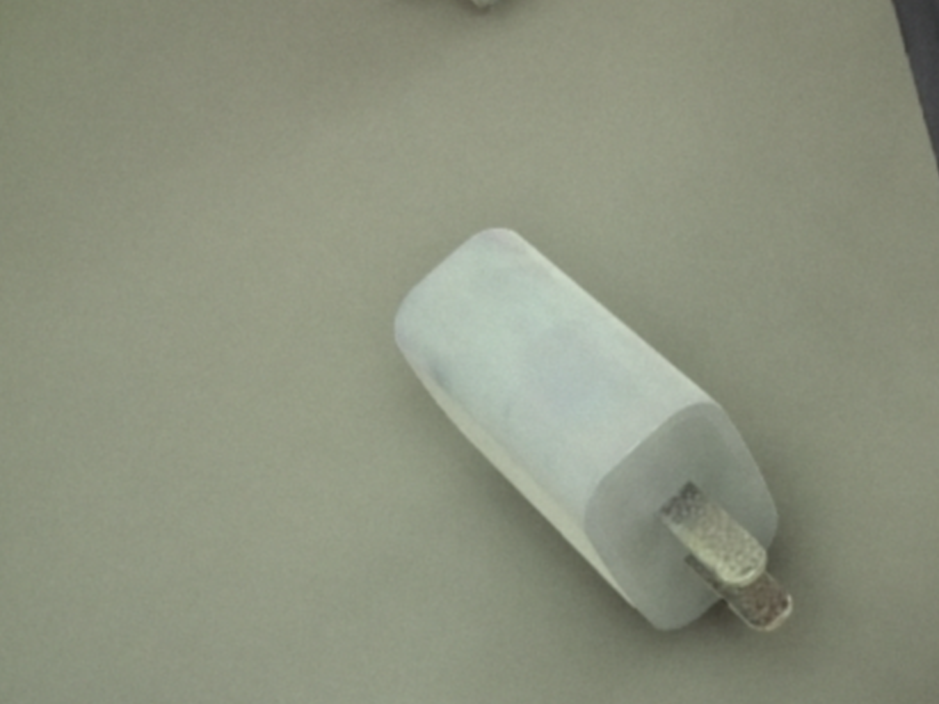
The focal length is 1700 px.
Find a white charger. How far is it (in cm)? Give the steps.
Position in the image: (496, 328)
Endpoints: (439, 265), (785, 617)
Span in pixels = sqrt((785 - 439)**2 + (617 - 265)**2) = 494 px
Actual span ~ 6.5 cm
Distance from the camera = focal length * actual span / span in pixels = 1700 * 6.5 / 494 = 22.4 cm
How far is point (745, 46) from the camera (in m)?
0.284
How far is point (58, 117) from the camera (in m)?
0.340
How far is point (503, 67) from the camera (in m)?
0.302
